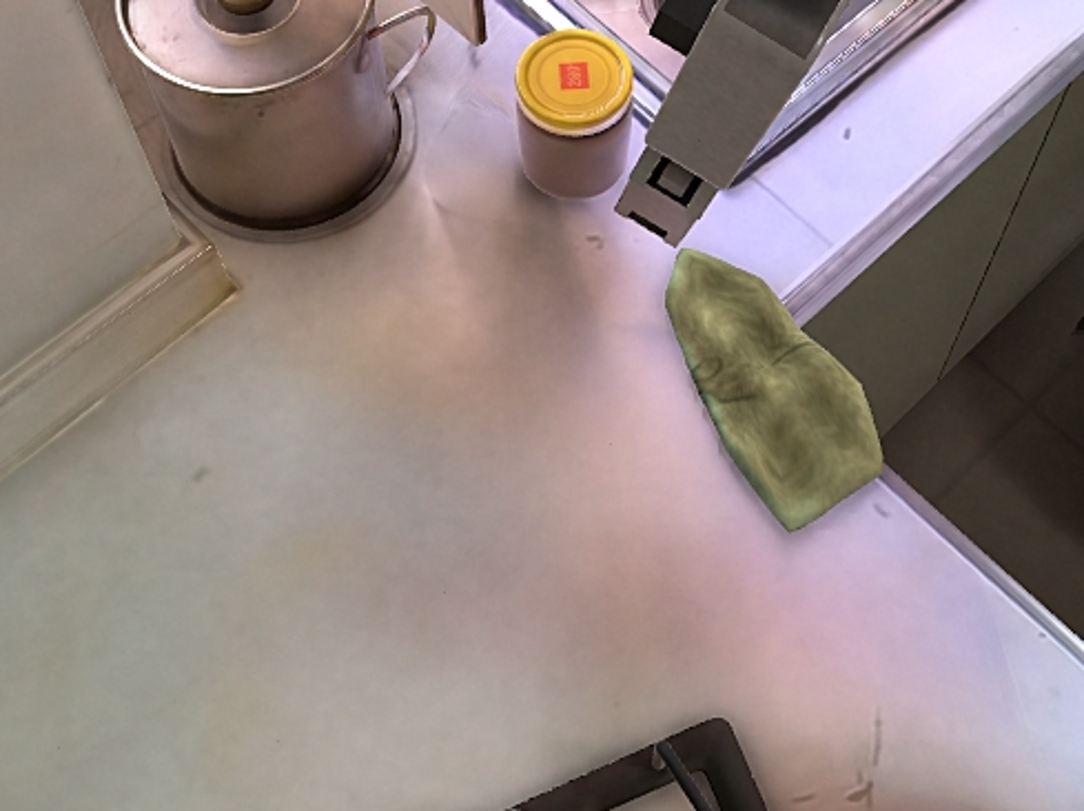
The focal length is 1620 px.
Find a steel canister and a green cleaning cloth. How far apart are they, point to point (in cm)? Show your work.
Steel canister: pixel (346, 118), depth ~ 89.3 cm
Green cleaning cloth: pixel (776, 426), depth ~ 88.2 cm
Offset across the image ~ 29.0 cm
Depth offset = 89.3 - 88.2 = 1.1 cm
Distance = sqrt(offset across the image**2 + depth offset**2) = sqrt(29.0**2 + 1.1**2) = 29.0 cm
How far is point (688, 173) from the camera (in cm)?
68.8
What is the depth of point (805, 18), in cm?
56.1
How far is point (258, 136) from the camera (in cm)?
86.5
